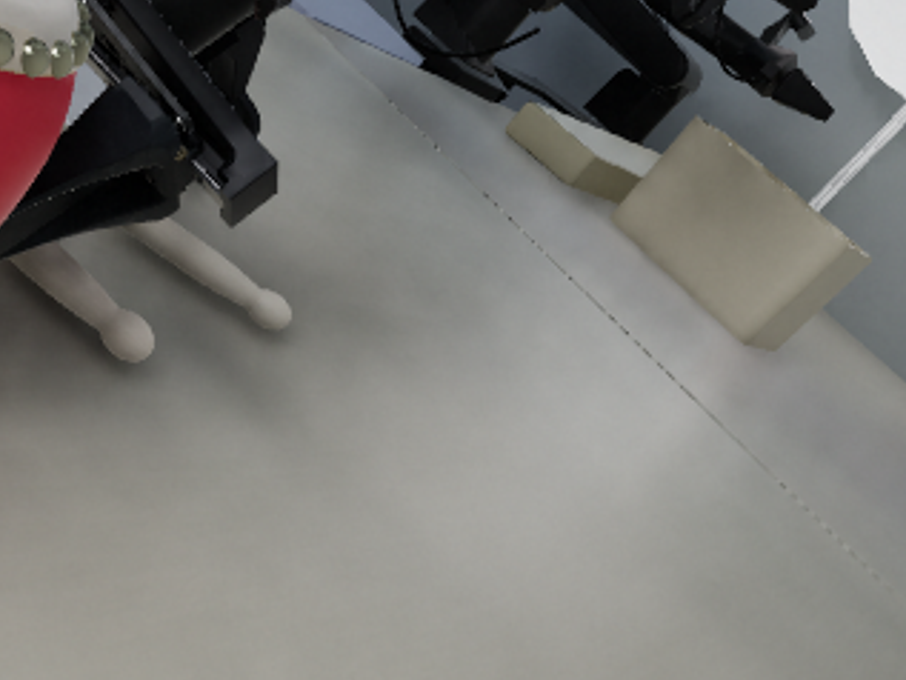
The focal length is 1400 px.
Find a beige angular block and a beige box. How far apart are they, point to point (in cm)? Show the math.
Beige angular block: at (570, 147), depth: about 148.4 cm
Beige box: at (721, 198), depth: about 144.4 cm
Difference in the image plane: about 15.7 cm
Depth difference = 148.4 - 144.4 = 4.0 cm
Straight-line distance = sqrt(difference in the image plane^2 + depth difference^2) = sqrt(15.7^2 + 4.0^2) = 16.2 cm
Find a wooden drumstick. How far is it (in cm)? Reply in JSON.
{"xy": [81, 301], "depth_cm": 46.1}
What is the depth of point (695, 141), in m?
1.466
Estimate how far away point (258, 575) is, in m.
0.414
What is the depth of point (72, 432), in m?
0.409
